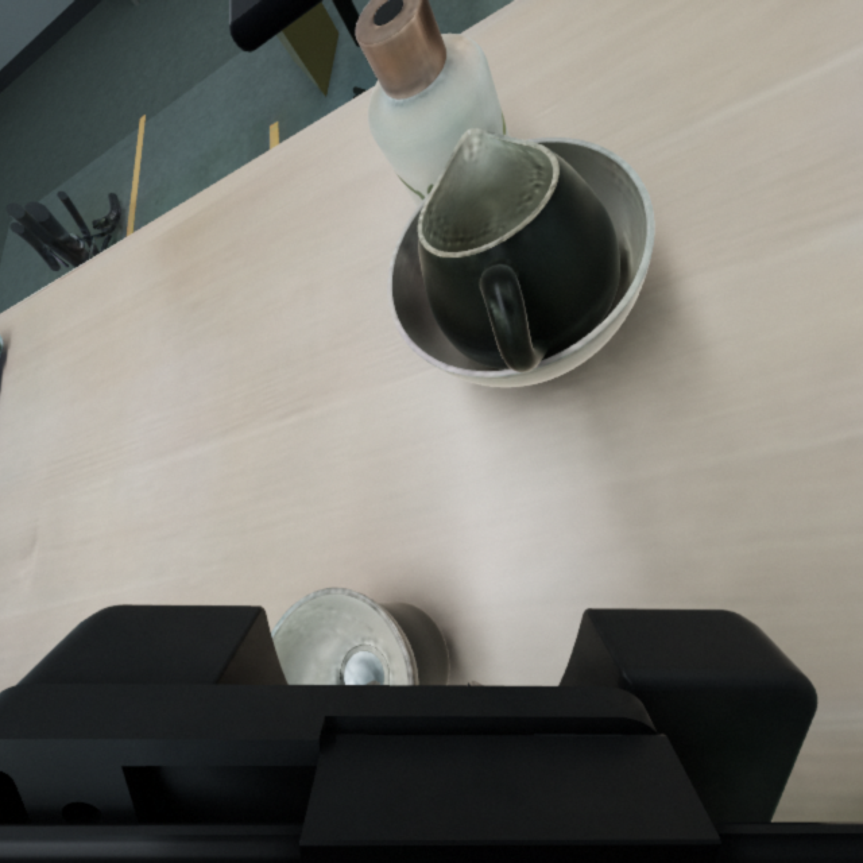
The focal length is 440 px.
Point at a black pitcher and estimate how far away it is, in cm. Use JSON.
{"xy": [538, 240], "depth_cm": 15.6}
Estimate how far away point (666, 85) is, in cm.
24.8
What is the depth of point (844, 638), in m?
0.16
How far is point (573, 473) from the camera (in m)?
0.21
